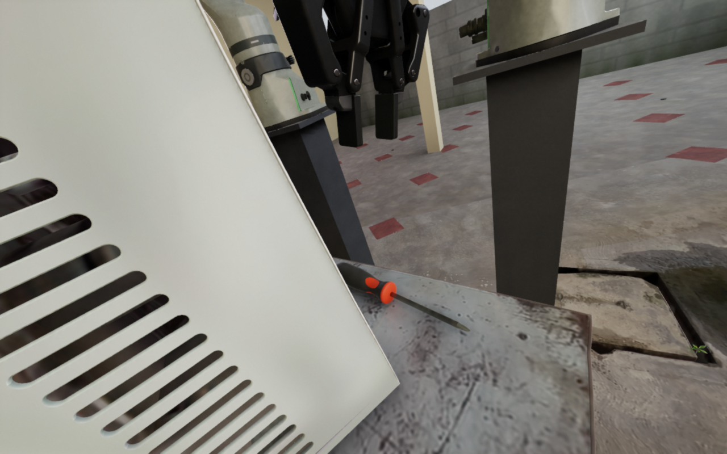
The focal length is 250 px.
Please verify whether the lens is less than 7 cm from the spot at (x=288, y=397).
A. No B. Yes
A
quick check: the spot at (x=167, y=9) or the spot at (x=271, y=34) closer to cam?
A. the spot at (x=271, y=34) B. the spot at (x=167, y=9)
B
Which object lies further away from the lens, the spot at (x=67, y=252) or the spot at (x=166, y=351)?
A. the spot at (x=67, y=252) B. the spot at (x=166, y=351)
B
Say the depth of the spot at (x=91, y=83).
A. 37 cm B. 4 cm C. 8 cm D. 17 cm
C
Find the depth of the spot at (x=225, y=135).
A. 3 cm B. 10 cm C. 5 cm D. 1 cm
B
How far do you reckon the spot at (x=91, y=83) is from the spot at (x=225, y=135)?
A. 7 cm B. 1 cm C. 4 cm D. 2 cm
C
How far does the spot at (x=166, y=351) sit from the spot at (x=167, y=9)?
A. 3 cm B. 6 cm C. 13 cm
C
